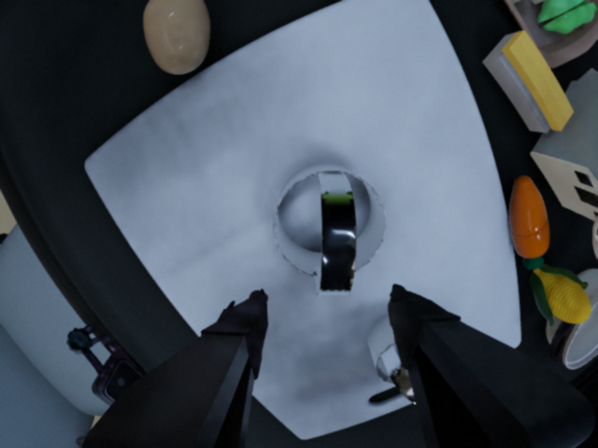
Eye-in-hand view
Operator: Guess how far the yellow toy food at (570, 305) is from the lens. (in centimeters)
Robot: ~17.3 centimeters
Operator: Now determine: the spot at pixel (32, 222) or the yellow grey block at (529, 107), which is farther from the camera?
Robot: The spot at pixel (32, 222)
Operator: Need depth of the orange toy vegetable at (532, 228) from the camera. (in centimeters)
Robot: ~18.2 centimeters
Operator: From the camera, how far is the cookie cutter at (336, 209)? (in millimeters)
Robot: ~128 millimeters
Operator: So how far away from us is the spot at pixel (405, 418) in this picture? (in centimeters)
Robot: ~29.6 centimeters
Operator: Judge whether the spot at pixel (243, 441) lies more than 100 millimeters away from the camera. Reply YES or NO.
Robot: NO
